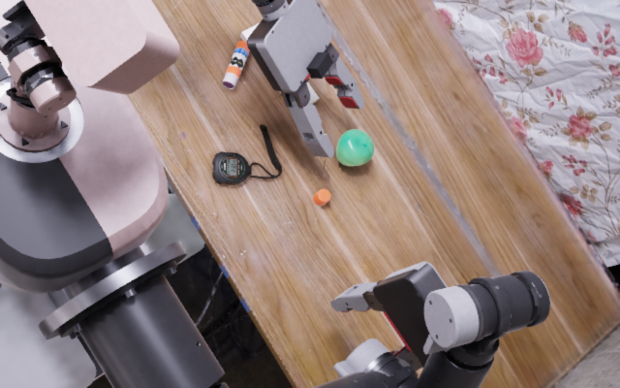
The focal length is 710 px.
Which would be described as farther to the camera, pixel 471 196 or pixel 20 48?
pixel 471 196

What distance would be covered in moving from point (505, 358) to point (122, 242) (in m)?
0.953

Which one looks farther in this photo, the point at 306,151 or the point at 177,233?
the point at 177,233

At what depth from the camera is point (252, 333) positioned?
2.114 m

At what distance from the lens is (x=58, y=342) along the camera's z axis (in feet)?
3.604

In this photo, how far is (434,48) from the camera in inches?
61.31

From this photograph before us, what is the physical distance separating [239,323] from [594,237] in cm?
104.2

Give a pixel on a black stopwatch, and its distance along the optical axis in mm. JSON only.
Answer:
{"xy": [239, 170], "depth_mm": 1282}

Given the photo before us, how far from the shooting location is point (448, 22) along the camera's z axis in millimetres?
1589

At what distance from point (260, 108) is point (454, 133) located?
0.434 meters

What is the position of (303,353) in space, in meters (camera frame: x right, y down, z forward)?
(-0.011, 0.281, 1.245)

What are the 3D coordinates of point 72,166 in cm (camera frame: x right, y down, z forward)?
(-22.6, -2.6, 67.0)

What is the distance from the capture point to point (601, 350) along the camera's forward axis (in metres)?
1.458

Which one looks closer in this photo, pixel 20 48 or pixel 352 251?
pixel 20 48

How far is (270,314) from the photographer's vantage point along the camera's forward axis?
1.244m

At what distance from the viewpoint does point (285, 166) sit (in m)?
1.339

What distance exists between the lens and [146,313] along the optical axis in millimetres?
703

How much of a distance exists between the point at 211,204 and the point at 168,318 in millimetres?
562
